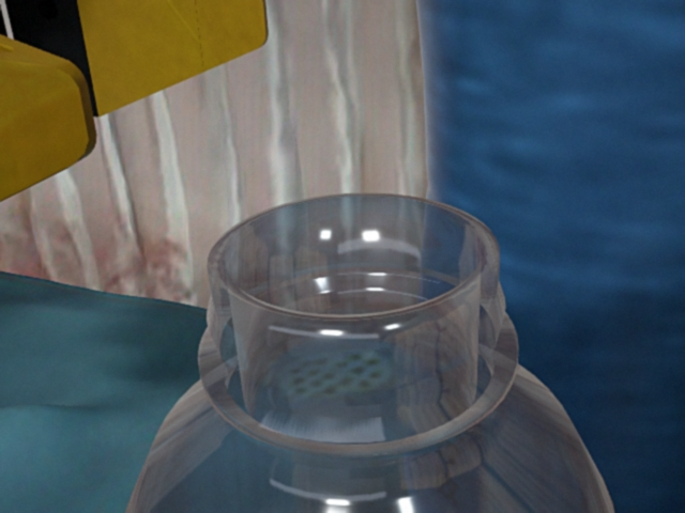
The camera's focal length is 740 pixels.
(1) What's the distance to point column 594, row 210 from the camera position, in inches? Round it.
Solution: 5
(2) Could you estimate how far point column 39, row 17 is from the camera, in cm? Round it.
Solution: 22
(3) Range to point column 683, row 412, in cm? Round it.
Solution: 13
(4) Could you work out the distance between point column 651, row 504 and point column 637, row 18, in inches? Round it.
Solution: 3
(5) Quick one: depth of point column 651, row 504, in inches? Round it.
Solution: 5
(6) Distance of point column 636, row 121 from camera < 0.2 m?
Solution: Yes.
